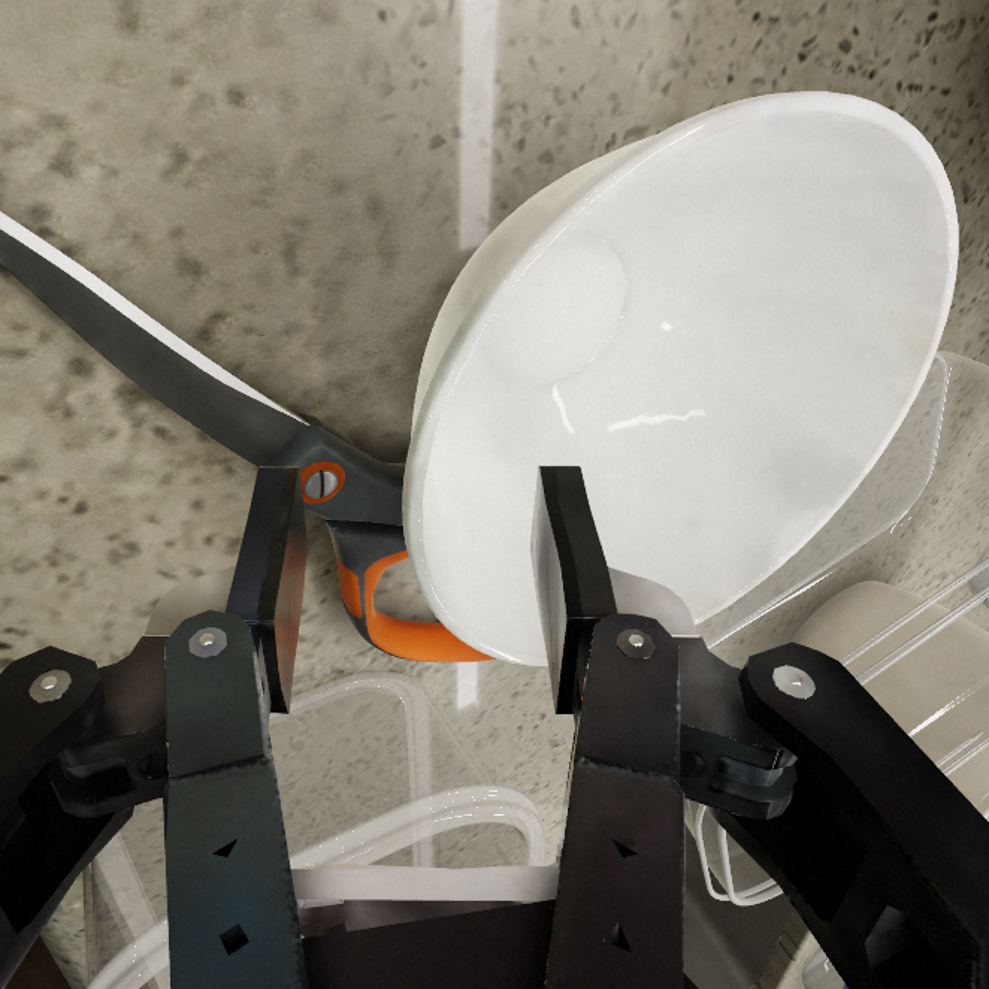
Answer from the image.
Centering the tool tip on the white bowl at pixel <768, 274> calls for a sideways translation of 0.082 meters right.
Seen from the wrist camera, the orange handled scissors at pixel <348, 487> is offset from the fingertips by 0.017 meters left.
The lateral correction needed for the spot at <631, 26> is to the right.
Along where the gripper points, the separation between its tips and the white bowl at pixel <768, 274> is 0.061 meters.
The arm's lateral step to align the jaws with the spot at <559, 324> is 0.035 meters right.
